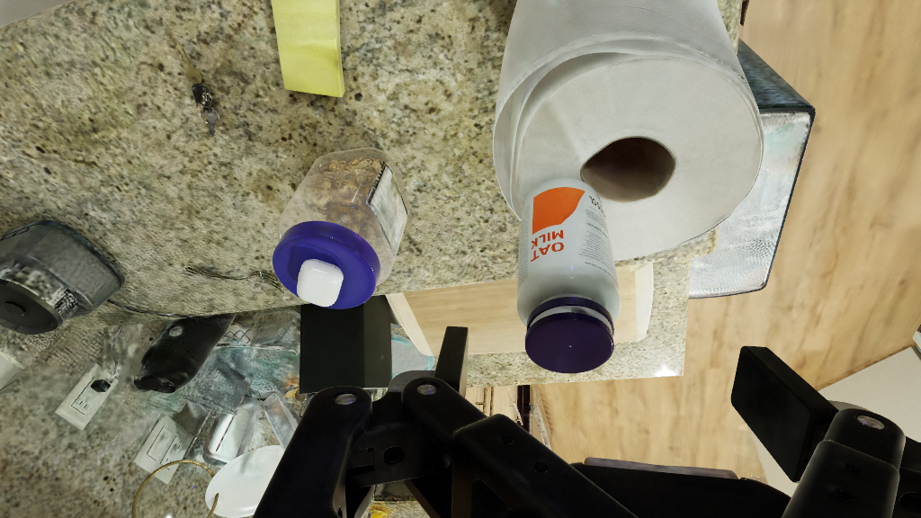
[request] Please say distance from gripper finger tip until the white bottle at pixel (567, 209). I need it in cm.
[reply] about 9.3 centimeters
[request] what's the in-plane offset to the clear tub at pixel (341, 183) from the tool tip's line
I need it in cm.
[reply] 21.8 centimeters left; 0.9 centimeters up
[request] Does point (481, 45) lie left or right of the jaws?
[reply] left
